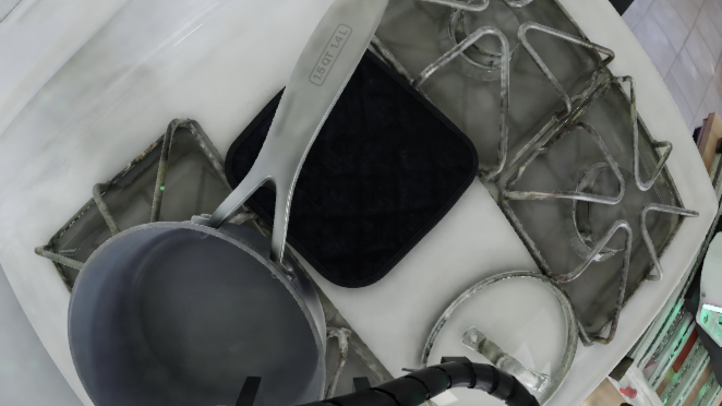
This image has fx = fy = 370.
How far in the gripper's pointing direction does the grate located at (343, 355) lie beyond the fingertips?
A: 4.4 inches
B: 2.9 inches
A: 4.4 inches
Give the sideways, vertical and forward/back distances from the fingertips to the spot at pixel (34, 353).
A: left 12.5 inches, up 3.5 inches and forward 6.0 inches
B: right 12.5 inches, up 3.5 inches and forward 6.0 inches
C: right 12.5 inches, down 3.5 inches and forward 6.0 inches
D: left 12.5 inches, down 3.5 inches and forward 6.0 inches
D: left 12.5 inches, down 3.5 inches and forward 6.0 inches
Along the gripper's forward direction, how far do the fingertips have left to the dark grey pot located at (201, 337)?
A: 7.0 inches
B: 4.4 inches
B: 4.4 inches
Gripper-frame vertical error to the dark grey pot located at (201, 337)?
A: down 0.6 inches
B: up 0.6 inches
A: down 0.6 inches
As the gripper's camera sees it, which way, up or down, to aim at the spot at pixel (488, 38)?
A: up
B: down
A: up
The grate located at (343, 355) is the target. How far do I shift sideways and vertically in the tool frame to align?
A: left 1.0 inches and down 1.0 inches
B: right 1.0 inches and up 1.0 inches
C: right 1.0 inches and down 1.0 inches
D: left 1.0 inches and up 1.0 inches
C: right 1.0 inches and down 1.0 inches
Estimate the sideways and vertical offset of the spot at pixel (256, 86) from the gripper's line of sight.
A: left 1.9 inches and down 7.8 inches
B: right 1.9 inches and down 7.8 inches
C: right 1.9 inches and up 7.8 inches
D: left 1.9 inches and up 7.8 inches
D: left 1.9 inches and up 7.8 inches
